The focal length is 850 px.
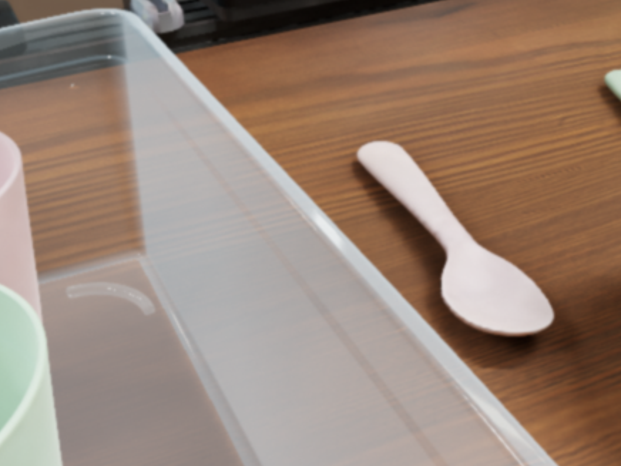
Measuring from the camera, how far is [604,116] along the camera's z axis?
43.3cm

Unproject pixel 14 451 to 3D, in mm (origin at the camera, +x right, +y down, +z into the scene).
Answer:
(-52, 38, 146)

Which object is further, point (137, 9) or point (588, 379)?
point (137, 9)

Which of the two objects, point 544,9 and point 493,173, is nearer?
point 493,173

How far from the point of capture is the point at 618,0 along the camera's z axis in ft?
1.90

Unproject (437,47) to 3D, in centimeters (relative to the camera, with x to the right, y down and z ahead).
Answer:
(7.9, -11.4, 52.5)

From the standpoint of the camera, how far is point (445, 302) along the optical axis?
0.983 ft

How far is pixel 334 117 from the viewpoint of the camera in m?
0.45

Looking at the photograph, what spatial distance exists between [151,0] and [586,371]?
1.221 ft

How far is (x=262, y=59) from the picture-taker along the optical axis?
20.66 inches

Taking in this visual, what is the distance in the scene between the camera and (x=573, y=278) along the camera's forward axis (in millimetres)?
319

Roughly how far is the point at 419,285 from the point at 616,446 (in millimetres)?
95

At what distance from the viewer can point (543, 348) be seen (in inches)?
11.31

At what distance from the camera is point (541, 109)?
1.455ft

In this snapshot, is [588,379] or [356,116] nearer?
[588,379]

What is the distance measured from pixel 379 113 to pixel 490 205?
10.7cm

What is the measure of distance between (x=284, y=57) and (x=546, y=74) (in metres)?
0.16
